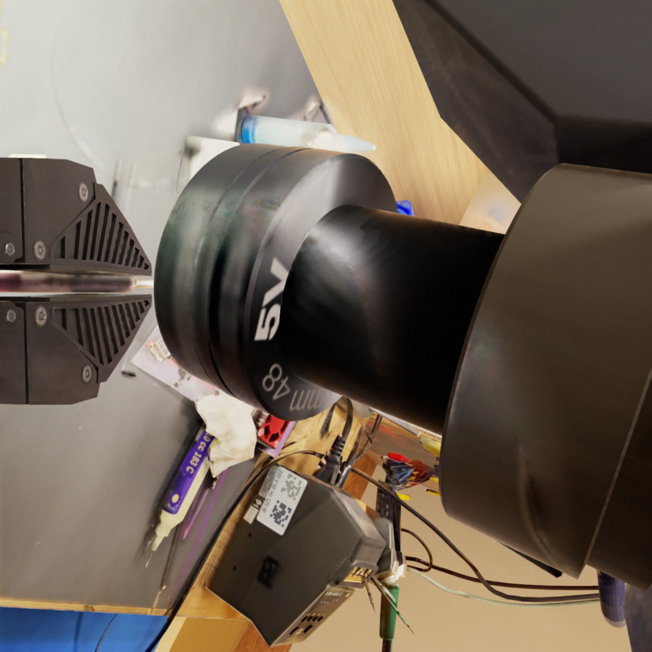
[INFO] the dark grey soldering station near column 295, row 534 depth (from camera): 46.8 centimeters
[INFO] the white crumpled tissue near column 231, row 414 depth (from camera): 39.1 centimeters
[INFO] pixel column 560, row 133 depth (from camera): 10.5 centimeters
[INFO] pixel column 296, row 482 depth (from camera): 49.0 centimeters
[INFO] pixel column 620, row 107 depth (from camera): 9.7 centimeters
